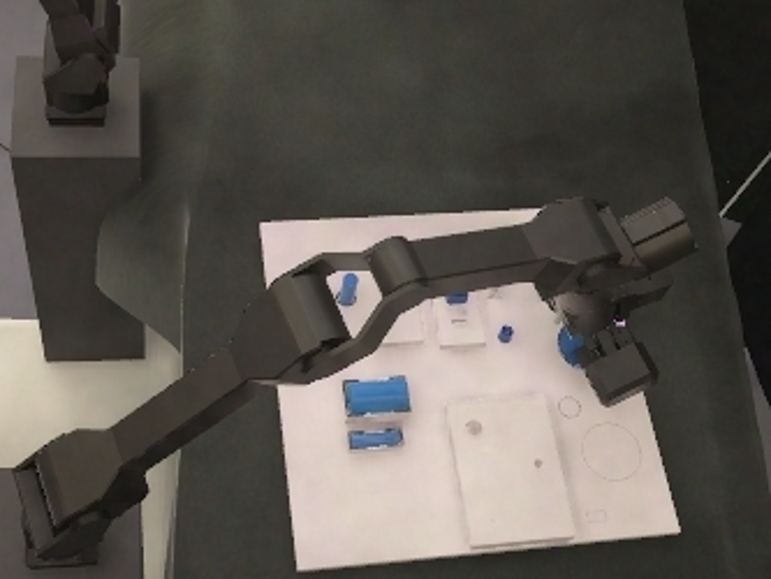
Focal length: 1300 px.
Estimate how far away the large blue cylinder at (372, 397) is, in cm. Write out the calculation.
Real size ≈ 6.3 cm
Opposite edges: (347, 397), (409, 397)
Apparent size = 409 - 347 = 62 px
Depth = focal length * real size / apparent size = 1300 * 6.3 / 62 = 132.1 cm
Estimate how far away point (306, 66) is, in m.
1.55
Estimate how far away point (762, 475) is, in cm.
135.0
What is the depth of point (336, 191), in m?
1.46
